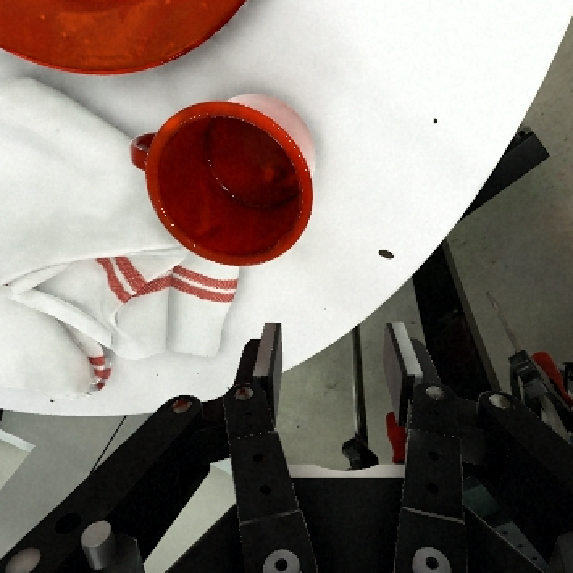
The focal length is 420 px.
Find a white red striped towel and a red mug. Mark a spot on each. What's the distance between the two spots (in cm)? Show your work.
White red striped towel: pixel (21, 181), depth ≈ 31.1 cm
Red mug: pixel (218, 191), depth ≈ 30.4 cm
Gap across the image ≈ 14.7 cm
Depth gap = 31.1 − 30.4 = 0.7 cm
Distance = √(gap across the image² + depth gap²) = √(14.7² + 0.7²) = 14.7 cm
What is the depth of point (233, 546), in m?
0.083
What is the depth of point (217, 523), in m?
0.088
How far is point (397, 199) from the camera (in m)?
0.305
